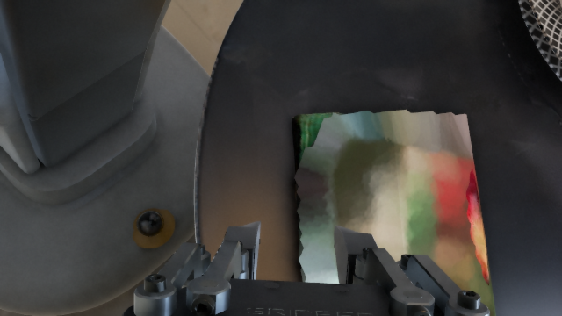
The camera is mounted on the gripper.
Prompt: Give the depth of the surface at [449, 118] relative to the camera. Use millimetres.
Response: I'd estimate 390mm.

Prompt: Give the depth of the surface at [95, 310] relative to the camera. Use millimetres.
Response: I'd estimate 972mm.

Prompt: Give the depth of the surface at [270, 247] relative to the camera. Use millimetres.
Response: I'd estimate 324mm.

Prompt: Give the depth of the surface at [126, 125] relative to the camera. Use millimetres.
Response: I'd estimate 762mm.

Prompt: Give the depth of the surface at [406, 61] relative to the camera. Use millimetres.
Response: I'd estimate 410mm.

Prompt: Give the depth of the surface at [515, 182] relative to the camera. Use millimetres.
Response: I'd estimate 398mm.

